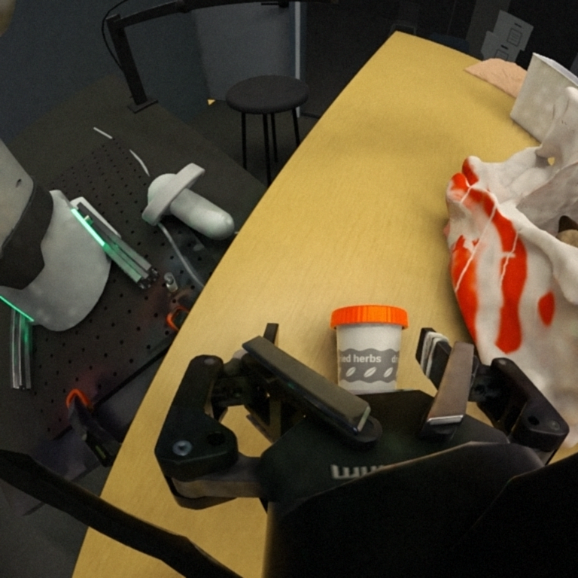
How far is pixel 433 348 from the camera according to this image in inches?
5.32

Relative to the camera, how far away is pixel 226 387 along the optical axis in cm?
10.9

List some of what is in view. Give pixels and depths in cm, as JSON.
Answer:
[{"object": "controller", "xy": [181, 201], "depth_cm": 29.2}, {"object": "stool", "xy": [264, 92], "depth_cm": 105.9}, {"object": "flat pinkish slab", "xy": [499, 74], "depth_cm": 47.6}]

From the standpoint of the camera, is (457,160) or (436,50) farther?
(436,50)

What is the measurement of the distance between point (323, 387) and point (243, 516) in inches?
5.66

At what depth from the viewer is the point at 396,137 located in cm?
30.9

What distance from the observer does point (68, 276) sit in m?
0.239

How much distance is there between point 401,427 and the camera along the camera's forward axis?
0.252ft

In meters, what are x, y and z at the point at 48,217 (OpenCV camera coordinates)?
(-0.236, -0.070, 0.199)

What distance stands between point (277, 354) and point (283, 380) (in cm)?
1.4

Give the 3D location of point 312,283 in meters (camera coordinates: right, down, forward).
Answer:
(0.019, -0.004, 0.220)

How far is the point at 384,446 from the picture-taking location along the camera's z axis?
0.069m

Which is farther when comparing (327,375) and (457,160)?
(457,160)

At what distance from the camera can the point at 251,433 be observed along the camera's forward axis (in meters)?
0.172

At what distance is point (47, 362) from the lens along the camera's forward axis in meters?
0.250

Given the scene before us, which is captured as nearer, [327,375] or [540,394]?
[540,394]

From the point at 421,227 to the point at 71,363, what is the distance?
40.7 centimetres

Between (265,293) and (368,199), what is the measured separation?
0.139 m
